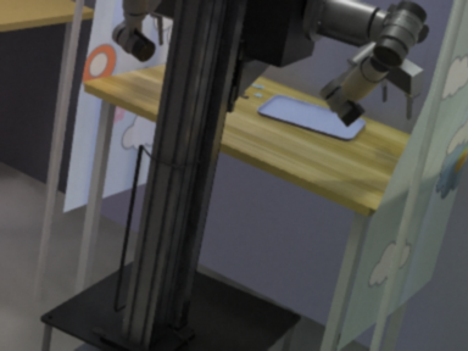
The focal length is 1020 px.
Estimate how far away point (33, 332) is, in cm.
303.0
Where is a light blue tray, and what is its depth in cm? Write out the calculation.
Position in the image: (301, 117)
Endpoints: (264, 103), (359, 132)
Size in pixels = √((359 - 264)² + (132 - 103)²) = 99 px
Actual size ≈ 29.7 cm
Depth = focal length · actual size / size in pixels = 1020 · 29.7 / 99 = 306.0 cm
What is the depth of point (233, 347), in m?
2.586
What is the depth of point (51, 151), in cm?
378.3
